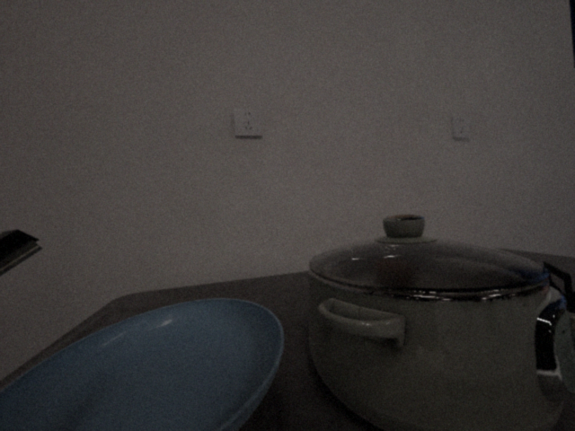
<question>Find the distance between the pot lid at x=413, y=254 and the camera.
[A] 18.0 inches [B] 4.6 inches [C] 9.1 inches</question>
<answer>C</answer>
<question>Depth reading at pixel x=52, y=89?
[A] 15.5 inches [B] 25.3 inches</question>
<answer>B</answer>
<question>Distance of pixel x=175, y=260 from the lens?
[A] 17.9 inches [B] 27.9 inches [C] 43.5 inches [D] 11.4 inches</question>
<answer>B</answer>
<question>Pixel x=3, y=171: less than 60 inches from camera?
[A] Yes [B] No</question>
<answer>A</answer>
